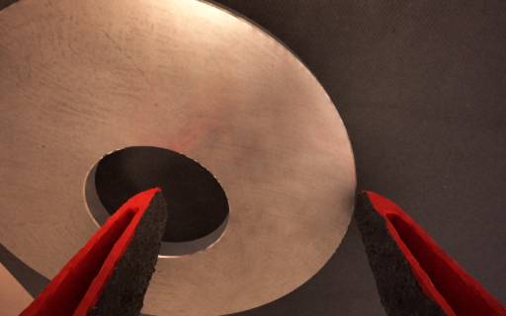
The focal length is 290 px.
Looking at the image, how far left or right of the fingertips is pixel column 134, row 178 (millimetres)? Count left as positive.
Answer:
59
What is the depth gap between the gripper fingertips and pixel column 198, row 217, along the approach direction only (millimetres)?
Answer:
35
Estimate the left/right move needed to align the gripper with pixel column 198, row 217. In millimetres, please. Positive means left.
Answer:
31
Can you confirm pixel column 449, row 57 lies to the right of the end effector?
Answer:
Yes.
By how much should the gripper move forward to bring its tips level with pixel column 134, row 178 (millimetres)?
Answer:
36
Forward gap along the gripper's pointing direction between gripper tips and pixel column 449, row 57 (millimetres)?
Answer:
34
